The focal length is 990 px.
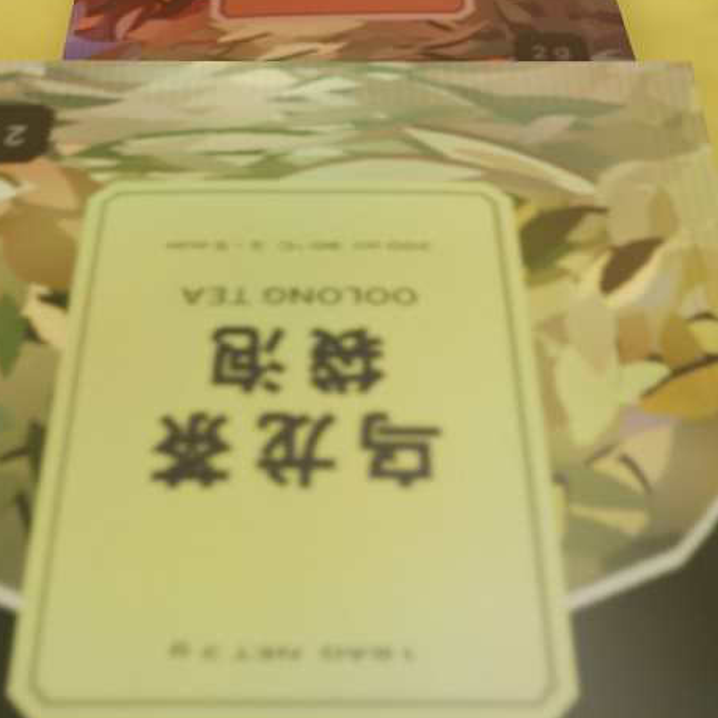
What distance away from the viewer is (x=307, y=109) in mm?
97

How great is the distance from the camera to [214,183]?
0.295 ft

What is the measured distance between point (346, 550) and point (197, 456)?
1.3cm

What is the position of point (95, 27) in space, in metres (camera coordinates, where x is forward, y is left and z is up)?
(0.146, 0.038, 0.048)

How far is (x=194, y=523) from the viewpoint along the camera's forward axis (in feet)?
0.228

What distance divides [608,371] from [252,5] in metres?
0.091

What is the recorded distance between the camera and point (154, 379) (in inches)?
3.02

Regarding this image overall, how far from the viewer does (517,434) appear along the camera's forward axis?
7.5 cm

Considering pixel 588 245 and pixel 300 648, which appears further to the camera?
pixel 588 245

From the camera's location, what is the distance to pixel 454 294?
83 mm

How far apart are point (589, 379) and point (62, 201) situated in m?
0.048

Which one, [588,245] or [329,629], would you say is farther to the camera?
[588,245]

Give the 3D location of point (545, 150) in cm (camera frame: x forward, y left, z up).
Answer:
(9.5, -1.7, 1.9)

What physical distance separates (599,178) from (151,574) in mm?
55

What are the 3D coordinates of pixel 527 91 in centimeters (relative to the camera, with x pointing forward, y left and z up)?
(10.0, -1.6, 2.6)

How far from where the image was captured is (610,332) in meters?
0.082

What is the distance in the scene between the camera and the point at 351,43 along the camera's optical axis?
0.142 m

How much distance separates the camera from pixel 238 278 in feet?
0.271

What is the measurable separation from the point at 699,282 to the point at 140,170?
1.99 inches

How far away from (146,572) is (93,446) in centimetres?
1.1
